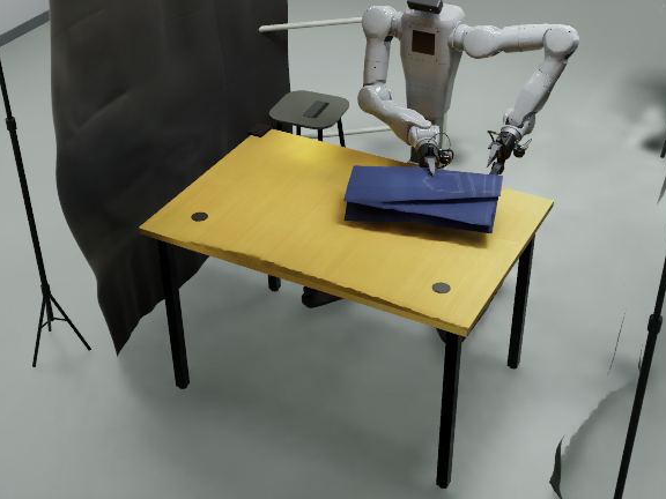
Between the gray stool at pixel (x=312, y=111) and the blue jeans at pixel (x=409, y=198), the nearer to the camera turns out to be the blue jeans.
Relative to the camera, point (x=530, y=44) sits at a depth of 3.66 m.
The direct distance between the blue jeans at pixel (x=409, y=198) and point (x=192, y=203) works out to 0.78 m.
In this image, the depth of point (x=370, y=298) is roughly 3.25 m.
Point (x=466, y=177) and the gray stool at pixel (x=312, y=111) are 1.10 m apart.
The nearer to the camera, of point (x=466, y=177) and point (x=117, y=326), is point (x=466, y=177).
